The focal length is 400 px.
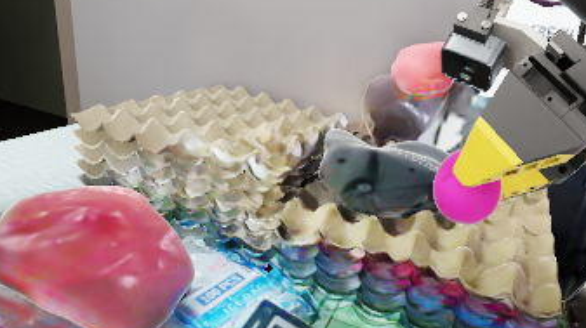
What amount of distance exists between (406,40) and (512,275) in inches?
15.66

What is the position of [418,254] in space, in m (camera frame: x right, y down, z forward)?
(0.129, 0.092, 0.387)

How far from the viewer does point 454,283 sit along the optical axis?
0.37m

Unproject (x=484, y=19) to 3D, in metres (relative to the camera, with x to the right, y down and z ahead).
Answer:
(0.134, -0.099, 0.262)

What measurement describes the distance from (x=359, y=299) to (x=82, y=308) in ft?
0.79

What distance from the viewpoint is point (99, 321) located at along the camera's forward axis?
1.141ft

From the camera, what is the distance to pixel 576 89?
0.20m

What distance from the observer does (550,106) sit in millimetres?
210

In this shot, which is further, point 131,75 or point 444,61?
point 131,75

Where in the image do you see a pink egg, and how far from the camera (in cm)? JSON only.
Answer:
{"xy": [468, 207], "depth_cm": 23.5}

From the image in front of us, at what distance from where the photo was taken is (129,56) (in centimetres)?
84.6

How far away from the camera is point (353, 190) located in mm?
420

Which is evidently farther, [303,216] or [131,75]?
[131,75]

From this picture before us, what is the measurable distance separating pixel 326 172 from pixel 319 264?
4.08 inches

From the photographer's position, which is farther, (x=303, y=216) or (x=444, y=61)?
(x=303, y=216)

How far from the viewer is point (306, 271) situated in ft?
1.46

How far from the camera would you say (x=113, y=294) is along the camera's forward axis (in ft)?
1.13

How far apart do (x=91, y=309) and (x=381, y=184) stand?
27.9 centimetres
